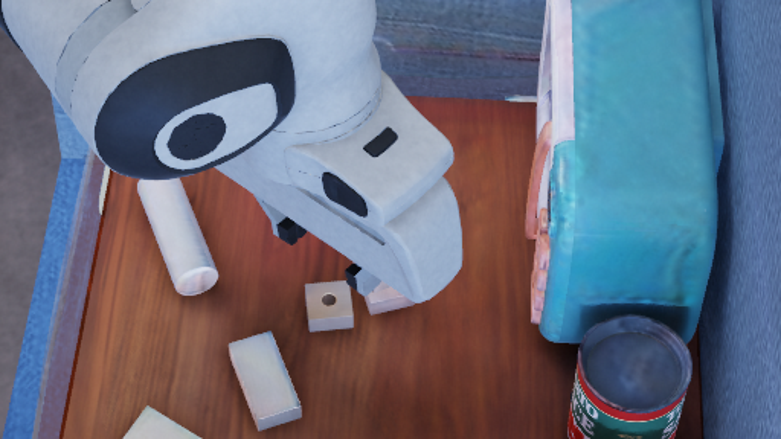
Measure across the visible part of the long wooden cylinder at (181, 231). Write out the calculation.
Physical span ≈ 2.9 cm
Edges: (157, 242), (198, 225)
Span in the image = √((198 - 157)² + (242 - 225)²) = 44 px
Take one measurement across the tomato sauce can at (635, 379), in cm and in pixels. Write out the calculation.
Physical span ≈ 6.7 cm
Edges: (575, 373), (687, 385)
Span in the image = √((687 - 575)² + (385 - 373)²) = 113 px
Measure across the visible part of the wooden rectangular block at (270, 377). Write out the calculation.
Physical span ≈ 3.1 cm
Edges: (242, 389), (287, 371)
Span in the image = √((287 - 242)² + (389 - 371)²) = 48 px
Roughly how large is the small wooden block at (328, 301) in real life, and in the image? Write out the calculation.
Physical span ≈ 3.2 cm
Edges: (327, 282), (331, 329)
Span in the image = √((331 - 327)² + (329 - 282)²) = 47 px
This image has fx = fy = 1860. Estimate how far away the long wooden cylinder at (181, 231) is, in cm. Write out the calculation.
Depth = focal length × physical span / span in the image = 1860 × 2.9 / 44 = 122.6 cm
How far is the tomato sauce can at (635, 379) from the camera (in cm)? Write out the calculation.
Depth = focal length × physical span / span in the image = 1860 × 6.7 / 113 = 110.3 cm
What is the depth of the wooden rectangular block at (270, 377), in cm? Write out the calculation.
Depth = focal length × physical span / span in the image = 1860 × 3.1 / 48 = 120.1 cm
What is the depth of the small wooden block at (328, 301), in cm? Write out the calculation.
Depth = focal length × physical span / span in the image = 1860 × 3.2 / 47 = 126.6 cm
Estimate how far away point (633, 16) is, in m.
1.184
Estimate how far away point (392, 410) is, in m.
1.184
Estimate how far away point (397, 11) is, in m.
1.482
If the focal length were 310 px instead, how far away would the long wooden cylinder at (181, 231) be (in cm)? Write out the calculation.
Depth = focal length × physical span / span in the image = 310 × 2.9 / 44 = 20.4 cm
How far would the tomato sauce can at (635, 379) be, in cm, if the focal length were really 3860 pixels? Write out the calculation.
Depth = focal length × physical span / span in the image = 3860 × 6.7 / 113 = 228.9 cm
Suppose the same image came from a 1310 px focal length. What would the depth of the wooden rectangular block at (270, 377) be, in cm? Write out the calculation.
Depth = focal length × physical span / span in the image = 1310 × 3.1 / 48 = 84.6 cm
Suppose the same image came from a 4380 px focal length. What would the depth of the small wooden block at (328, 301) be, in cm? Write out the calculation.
Depth = focal length × physical span / span in the image = 4380 × 3.2 / 47 = 298.2 cm
